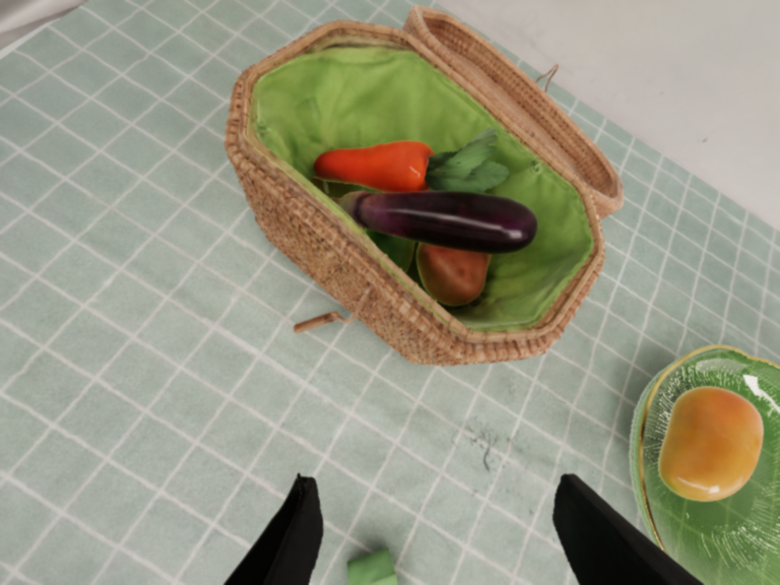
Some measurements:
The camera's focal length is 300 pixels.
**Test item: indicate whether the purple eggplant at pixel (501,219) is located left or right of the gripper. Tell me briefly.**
The purple eggplant at pixel (501,219)? right.

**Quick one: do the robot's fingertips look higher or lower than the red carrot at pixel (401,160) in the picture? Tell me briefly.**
The robot's fingertips are lower in the picture.

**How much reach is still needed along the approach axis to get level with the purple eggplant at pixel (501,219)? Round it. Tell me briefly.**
0.13 metres.

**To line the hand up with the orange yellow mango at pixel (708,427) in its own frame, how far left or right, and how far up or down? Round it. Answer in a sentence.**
Aligning the claw with the orange yellow mango at pixel (708,427) in gripper coordinates takes 0.27 metres to the right and 0.09 metres down.

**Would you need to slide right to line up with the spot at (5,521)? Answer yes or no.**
No

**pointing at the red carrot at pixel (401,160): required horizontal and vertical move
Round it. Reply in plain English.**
0.01 metres to the left and 0.13 metres up to line up with the red carrot at pixel (401,160).

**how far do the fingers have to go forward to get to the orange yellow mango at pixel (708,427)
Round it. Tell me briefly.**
Roughly 0.15 metres ahead of the tips.

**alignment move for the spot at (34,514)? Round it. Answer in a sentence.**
I'd say 0.27 metres to the left and 0.12 metres down.

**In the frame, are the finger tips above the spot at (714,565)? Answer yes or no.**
Yes.

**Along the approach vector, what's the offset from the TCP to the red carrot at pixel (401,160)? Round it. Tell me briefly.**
Close to 0.16 metres.

